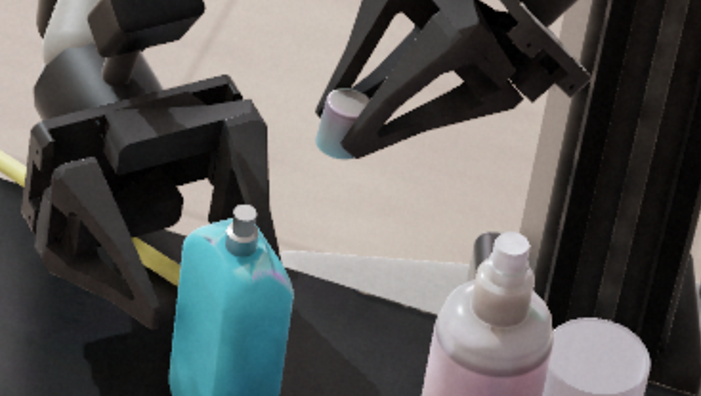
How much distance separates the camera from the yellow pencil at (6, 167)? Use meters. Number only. 1.66
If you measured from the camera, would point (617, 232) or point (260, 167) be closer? point (260, 167)
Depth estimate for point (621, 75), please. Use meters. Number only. 2.17
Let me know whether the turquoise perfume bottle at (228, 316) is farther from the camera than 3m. No.
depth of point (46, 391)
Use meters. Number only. 1.56
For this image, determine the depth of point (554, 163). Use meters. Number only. 2.24
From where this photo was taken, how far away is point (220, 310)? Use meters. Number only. 1.48
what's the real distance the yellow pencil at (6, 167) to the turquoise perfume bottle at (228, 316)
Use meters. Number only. 0.23
